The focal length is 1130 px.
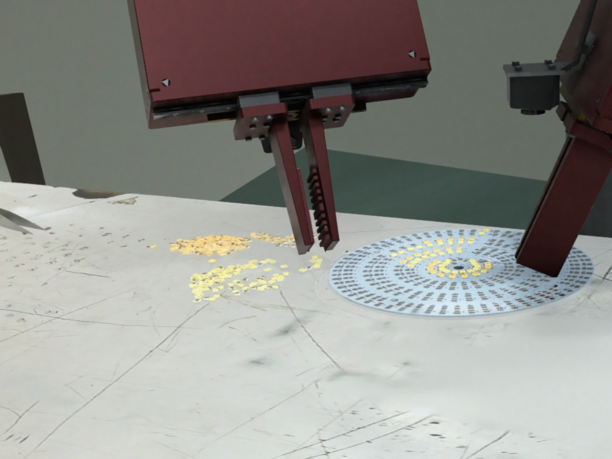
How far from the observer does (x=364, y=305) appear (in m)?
0.562

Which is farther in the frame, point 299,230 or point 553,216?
point 299,230

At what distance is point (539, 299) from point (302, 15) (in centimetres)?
21.3

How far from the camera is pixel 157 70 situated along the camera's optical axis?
617 millimetres

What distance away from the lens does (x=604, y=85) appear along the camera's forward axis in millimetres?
487

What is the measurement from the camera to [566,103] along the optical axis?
585 millimetres

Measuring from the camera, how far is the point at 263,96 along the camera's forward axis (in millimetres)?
626

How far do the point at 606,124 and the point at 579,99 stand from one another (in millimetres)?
49

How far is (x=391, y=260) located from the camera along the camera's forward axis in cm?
62.4

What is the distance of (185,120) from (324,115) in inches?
3.15

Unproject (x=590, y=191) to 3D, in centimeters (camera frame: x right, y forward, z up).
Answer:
(14.1, 56.1, 1.9)

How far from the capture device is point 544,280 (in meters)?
0.576

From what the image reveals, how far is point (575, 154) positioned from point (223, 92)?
0.193 metres

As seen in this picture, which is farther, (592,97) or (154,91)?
(154,91)

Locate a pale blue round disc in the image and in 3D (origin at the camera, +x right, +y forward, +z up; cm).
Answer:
(367, 279), at (3.2, 59.8, -2.6)

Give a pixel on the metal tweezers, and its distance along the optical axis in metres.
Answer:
[11, 218], 0.765 metres

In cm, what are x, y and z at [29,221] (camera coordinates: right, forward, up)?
(-18.2, 74.5, 0.5)

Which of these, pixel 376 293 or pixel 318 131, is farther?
pixel 318 131

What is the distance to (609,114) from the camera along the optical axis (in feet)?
1.569
